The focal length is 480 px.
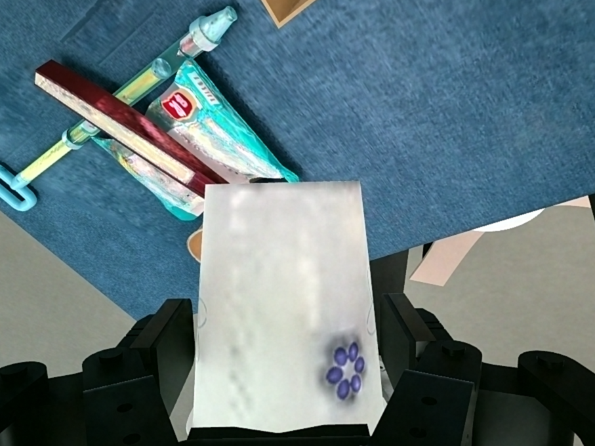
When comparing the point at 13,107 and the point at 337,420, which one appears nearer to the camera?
the point at 337,420

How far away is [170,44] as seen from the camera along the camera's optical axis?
506mm

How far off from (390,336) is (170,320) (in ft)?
0.201

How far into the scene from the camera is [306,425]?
0.131m

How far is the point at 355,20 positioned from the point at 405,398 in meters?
0.422

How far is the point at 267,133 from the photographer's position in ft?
1.808

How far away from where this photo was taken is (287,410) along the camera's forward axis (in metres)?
0.131

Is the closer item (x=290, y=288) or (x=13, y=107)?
(x=290, y=288)

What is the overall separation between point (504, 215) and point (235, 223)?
1.571ft

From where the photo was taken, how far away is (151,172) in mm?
602

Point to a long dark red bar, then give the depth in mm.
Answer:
(73, 96), 524 mm

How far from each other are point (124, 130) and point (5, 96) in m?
0.215

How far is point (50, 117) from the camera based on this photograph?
623 mm

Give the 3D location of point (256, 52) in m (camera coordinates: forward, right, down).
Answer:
(0.486, -0.041, -0.174)

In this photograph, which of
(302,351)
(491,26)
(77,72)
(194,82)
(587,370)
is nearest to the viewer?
(587,370)

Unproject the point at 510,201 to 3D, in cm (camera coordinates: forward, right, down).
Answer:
(52.9, 23.5, -2.4)

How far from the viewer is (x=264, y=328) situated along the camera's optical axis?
0.436 ft

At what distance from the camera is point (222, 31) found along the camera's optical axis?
0.458 m
